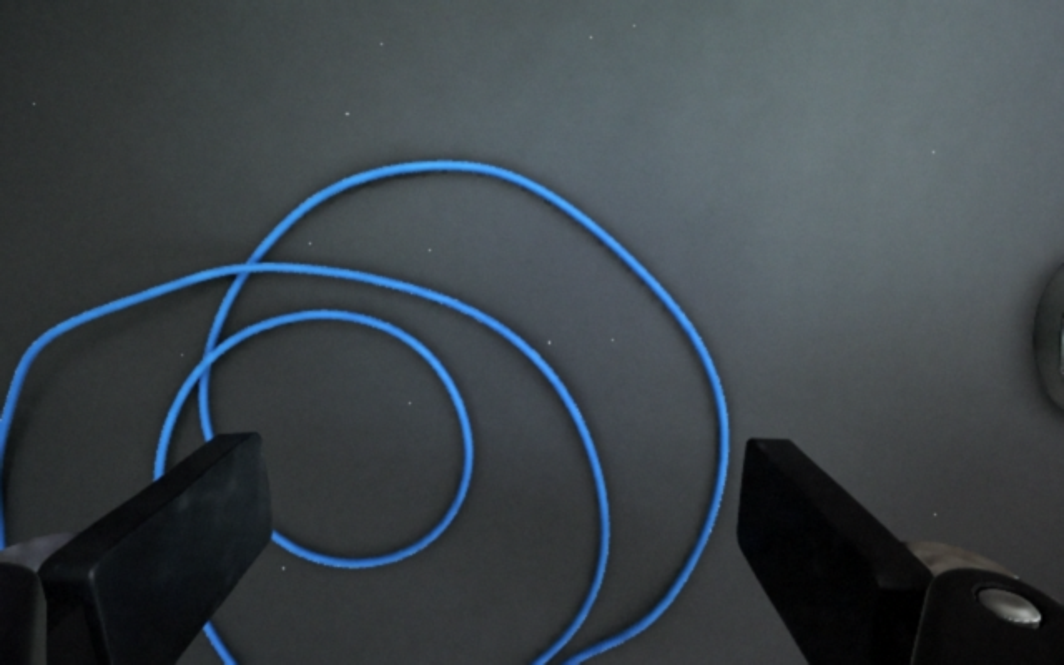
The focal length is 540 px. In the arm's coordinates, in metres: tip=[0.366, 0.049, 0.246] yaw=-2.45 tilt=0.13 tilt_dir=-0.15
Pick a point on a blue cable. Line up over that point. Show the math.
Blue cable: pixel (208, 356)
Spot straight below the gripper: (558, 313)
Error right in the image ≈ -0.258 m
Error up in the image ≈ -0.034 m
Image right, in the arm's axes = (cos(yaw), sin(yaw)) = (cos(-2.45), sin(-2.45)) = (-0.770, -0.638)
Image up, in the arm's axes = (-sin(yaw), cos(yaw)) = (0.638, -0.770)
Move = error right × image right + error up × image up = -0.258 × (-0.770, -0.638) + (-0.034) × (0.638, -0.770) = (0.177, 0.191) m
Target = tip + move = (0.366, 0.049) + (0.177, 0.191) = (0.543, 0.240) m
Distance to move = √(0.177² + 0.191²) = 0.260 m
Lined up to begin with (within 0.02 m)? 0.260 ≥ 0.02, so no
